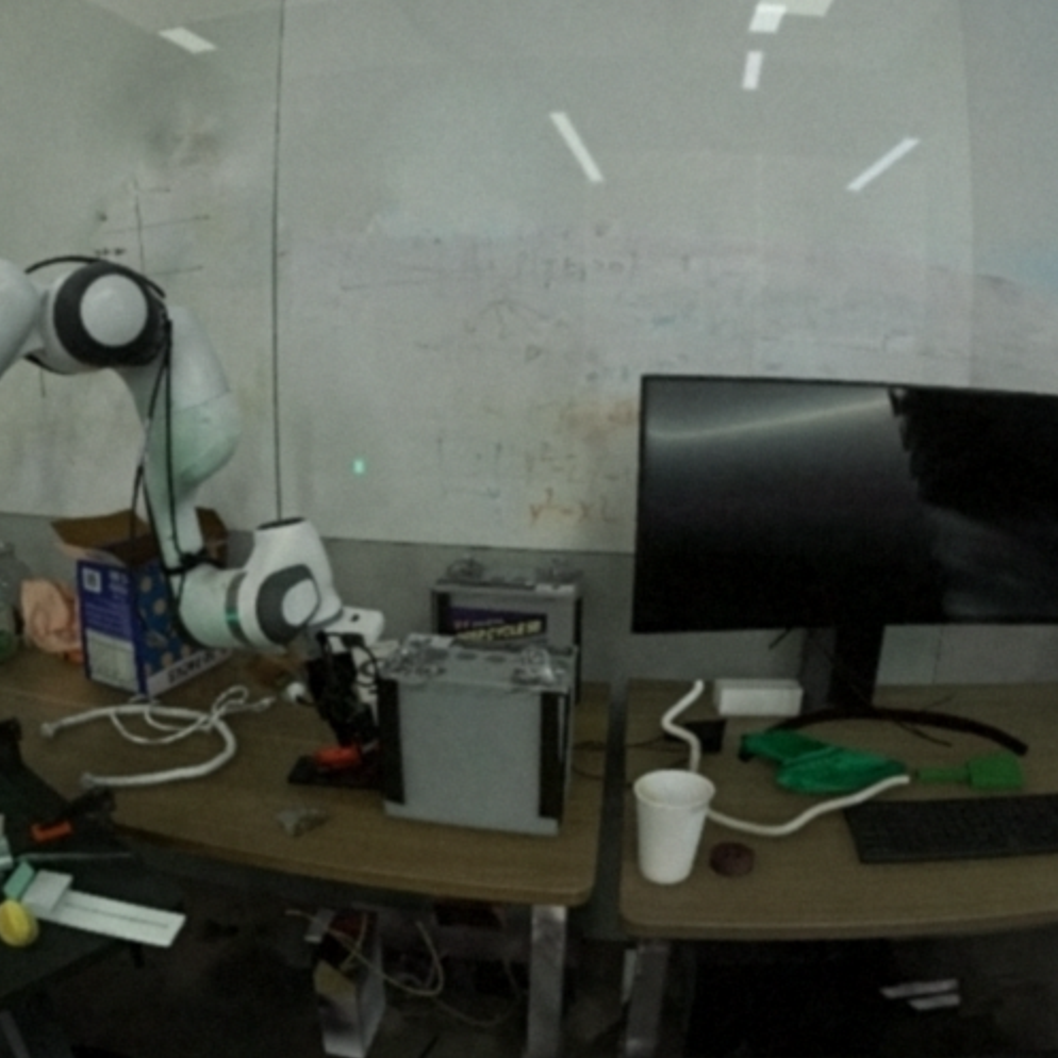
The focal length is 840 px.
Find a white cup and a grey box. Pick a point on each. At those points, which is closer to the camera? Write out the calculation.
White cup: pixel (667, 831), depth ≈ 84.9 cm
Grey box: pixel (482, 720), depth ≈ 96.2 cm
Depths: 84.9 < 96.2
Answer: white cup
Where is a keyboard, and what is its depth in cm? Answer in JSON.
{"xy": [990, 829], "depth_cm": 87.3}
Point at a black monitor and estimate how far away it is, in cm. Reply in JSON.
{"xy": [922, 480], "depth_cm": 111.2}
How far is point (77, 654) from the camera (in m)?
1.45
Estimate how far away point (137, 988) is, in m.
1.34
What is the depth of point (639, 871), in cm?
89.3
